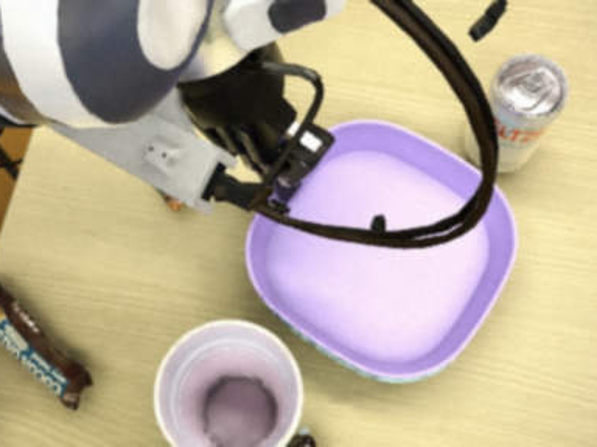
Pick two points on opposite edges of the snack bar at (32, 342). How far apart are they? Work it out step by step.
True size ≈ 2.8 cm
Opposite edges: (17, 358), (44, 330)
Size in the image = √((44 − 17)² + (358 − 330)²) = 39 px
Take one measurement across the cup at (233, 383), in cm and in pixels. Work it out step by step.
True size ≈ 9.1 cm
Opposite edges: (155, 383), (302, 383)
Size in the image = 302 − 155 = 147 px
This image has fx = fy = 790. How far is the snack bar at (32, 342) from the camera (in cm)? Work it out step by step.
Distance = focal length × true size ÷ size in the image = 790 × 2.8 ÷ 39 = 56.7 cm
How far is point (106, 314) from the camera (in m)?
0.636
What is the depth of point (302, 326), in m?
0.573
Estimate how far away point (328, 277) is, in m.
0.607
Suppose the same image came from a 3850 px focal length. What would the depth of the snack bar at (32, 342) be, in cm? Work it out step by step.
Distance = focal length × true size ÷ size in the image = 3850 × 2.8 ÷ 39 = 276.4 cm
